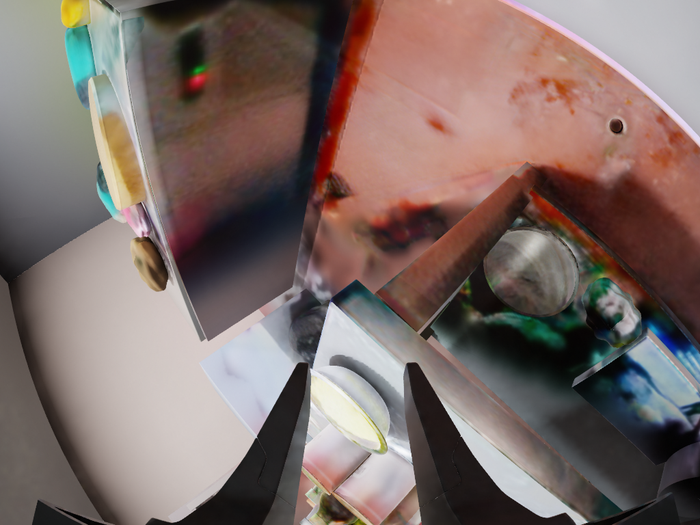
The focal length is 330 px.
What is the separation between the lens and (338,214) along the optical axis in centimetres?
160.0

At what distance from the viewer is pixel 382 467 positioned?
485mm

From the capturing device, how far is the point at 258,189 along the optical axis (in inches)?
46.42

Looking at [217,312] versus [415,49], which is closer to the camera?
[415,49]

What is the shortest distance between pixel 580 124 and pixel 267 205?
1142 millimetres

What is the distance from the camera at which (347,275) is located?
181.8cm

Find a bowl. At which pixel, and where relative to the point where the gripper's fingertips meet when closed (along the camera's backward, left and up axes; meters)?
(372, 406), offset (-0.272, -0.026, -0.143)

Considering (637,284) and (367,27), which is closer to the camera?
(637,284)

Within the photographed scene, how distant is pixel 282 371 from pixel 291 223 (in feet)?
3.011

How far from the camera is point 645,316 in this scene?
23.78 inches

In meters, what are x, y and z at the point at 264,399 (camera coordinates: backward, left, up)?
(-1.758, 0.498, -0.796)

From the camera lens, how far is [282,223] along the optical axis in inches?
58.54

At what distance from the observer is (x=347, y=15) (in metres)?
0.807

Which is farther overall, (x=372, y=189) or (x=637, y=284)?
(x=372, y=189)

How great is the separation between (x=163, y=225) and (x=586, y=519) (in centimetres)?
121.7

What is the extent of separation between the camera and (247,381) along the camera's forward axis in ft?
5.892

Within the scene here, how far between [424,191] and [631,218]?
0.726 m

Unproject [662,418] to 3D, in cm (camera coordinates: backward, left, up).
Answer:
(-56.8, -90.8, -45.4)
